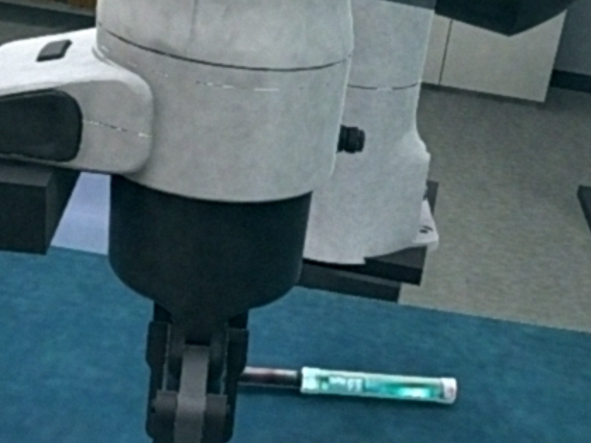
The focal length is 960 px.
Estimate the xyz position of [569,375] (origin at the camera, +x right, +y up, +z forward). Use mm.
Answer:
(196, -110, 665)

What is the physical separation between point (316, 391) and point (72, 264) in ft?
0.77

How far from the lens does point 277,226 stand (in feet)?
1.12

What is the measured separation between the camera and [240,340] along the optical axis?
1.233 ft

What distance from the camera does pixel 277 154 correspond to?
1.051ft

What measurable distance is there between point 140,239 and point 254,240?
4.0 centimetres

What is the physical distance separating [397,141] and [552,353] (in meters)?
0.20

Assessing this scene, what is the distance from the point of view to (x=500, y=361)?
67.2cm

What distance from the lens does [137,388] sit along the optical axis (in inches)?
23.37

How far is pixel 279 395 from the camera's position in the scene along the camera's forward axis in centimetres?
60.3

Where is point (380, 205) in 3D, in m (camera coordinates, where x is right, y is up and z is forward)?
(0.068, 0.012, 0.765)

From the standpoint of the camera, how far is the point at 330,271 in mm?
773

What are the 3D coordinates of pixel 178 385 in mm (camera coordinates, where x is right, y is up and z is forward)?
(-44, -62, 362)

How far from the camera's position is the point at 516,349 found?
0.69 metres

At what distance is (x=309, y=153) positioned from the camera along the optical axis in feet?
1.08
